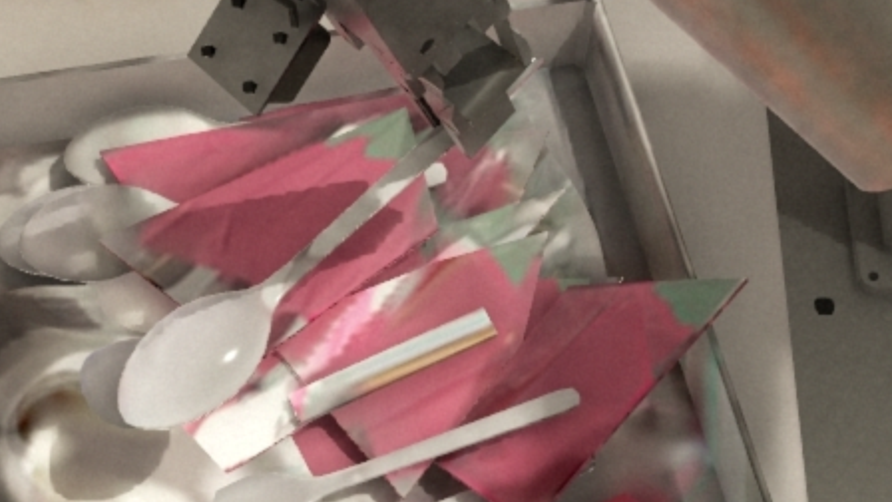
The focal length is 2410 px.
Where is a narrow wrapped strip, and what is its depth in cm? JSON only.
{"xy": [365, 381], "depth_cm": 80.8}
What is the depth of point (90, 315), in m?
0.826
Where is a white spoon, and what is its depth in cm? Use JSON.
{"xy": [196, 339], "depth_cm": 73.8}
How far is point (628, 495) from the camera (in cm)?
80.4
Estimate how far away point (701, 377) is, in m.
0.825
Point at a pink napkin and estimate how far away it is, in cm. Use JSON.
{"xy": [387, 425], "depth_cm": 80.5}
